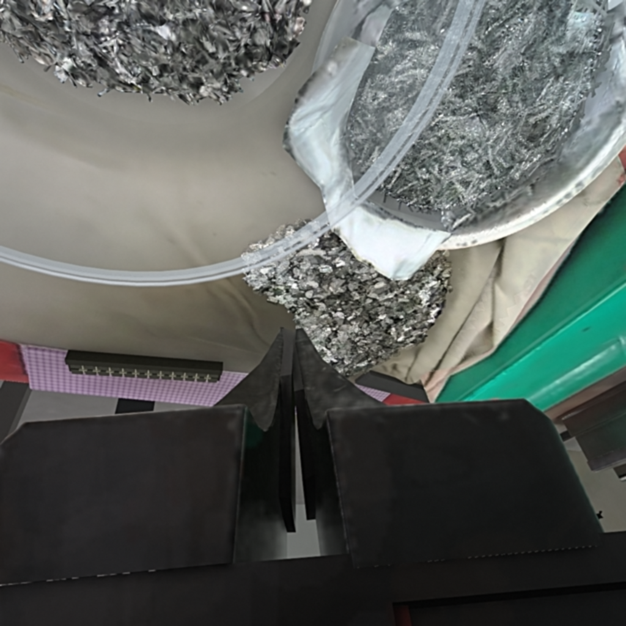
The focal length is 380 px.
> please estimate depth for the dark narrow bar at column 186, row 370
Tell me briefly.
Roughly 25.2 centimetres.
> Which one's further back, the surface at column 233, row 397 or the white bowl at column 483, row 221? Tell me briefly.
Farther: the white bowl at column 483, row 221
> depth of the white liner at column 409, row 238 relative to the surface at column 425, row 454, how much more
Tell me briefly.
Roughly 14.1 centimetres farther from the camera.
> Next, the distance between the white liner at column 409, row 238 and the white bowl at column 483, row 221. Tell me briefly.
Estimated: 3.8 centimetres.
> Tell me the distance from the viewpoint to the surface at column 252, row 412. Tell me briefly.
Looks like 7.4 centimetres.
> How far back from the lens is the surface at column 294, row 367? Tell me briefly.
Around 10.2 centimetres.
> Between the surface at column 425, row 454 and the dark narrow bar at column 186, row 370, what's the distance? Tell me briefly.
24.1 centimetres or so.
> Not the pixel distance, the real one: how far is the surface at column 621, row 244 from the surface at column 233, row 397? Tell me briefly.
Best guess: 20.2 centimetres.
